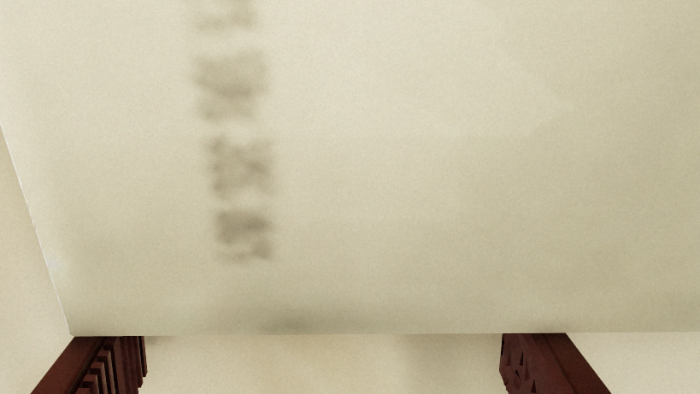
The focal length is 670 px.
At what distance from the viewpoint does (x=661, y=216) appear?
0.392 ft

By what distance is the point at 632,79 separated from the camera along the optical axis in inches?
4.10

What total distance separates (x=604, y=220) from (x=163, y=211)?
3.04 inches

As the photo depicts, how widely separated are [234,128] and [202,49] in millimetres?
14

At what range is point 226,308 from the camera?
0.127 metres

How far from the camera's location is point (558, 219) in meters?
0.119

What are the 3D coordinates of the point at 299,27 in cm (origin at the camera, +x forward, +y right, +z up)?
(9.7, -0.7, 2.5)

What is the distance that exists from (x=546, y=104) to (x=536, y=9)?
16 millimetres

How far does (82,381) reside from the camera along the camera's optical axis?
4.67 inches

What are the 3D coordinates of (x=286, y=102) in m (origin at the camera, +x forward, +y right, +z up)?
(0.103, -0.010, 0.015)

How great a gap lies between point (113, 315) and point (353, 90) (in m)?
0.065

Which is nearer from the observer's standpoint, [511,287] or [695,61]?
[695,61]

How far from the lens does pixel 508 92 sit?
10.4 centimetres

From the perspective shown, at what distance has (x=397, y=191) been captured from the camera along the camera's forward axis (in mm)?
114

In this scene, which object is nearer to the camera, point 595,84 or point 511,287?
point 595,84

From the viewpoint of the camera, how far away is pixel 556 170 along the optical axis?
0.113m

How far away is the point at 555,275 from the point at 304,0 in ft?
0.228

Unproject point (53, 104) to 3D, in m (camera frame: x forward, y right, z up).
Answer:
(0.102, -0.046, 0.014)

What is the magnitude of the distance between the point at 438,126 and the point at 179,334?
0.216 feet

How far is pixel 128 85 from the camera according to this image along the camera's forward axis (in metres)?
0.100
